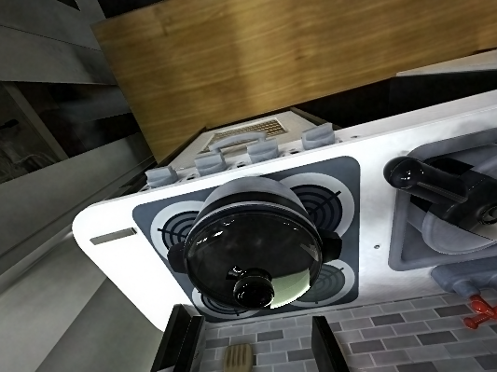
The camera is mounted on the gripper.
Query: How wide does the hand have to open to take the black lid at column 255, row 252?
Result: Around 11 cm
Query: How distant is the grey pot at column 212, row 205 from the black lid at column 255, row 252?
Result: Around 5 cm
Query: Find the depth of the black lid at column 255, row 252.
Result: Around 14 cm
